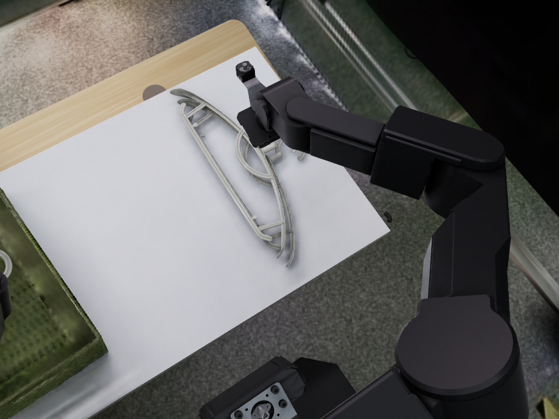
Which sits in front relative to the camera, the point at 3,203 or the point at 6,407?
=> the point at 6,407
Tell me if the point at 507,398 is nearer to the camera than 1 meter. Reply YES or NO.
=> YES
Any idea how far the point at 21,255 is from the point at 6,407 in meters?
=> 0.30 meters
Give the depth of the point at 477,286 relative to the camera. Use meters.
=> 0.75 meters
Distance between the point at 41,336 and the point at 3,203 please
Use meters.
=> 0.28 meters
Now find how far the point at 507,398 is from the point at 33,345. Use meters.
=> 0.87 meters
